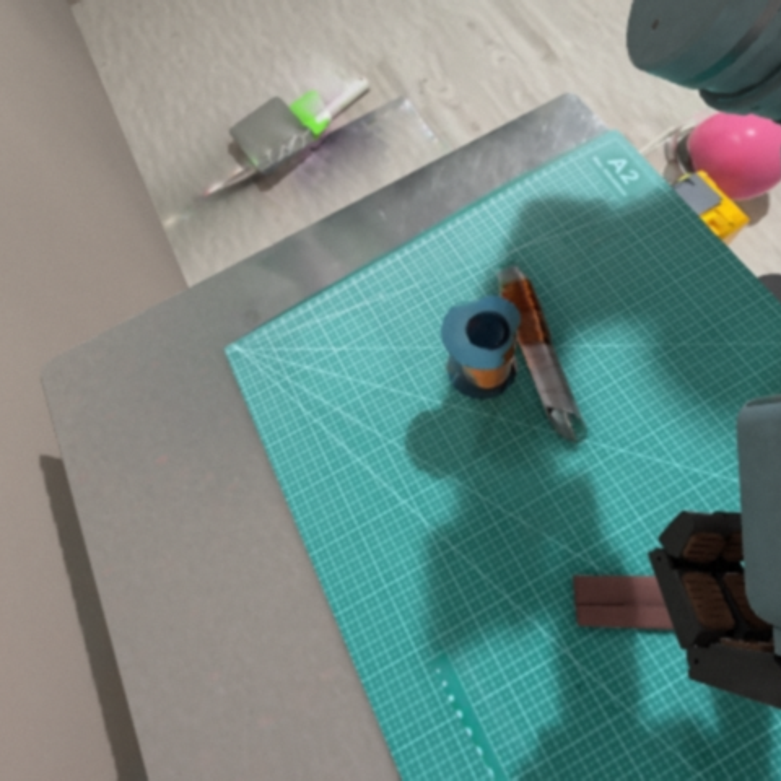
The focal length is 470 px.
From this photo, how wide is the copper wire spool? Round it. Write numbers in words.
Answer: Five centimetres.
Please tell me the depth of the copper wire spool as seen from the camera. Round it. Write numbers in words.
Answer: Thirty-six centimetres.
How far from the camera would you say the copper grey cylinder is? Round it. Write numbers in words.
Answer: Thirty-seven centimetres.
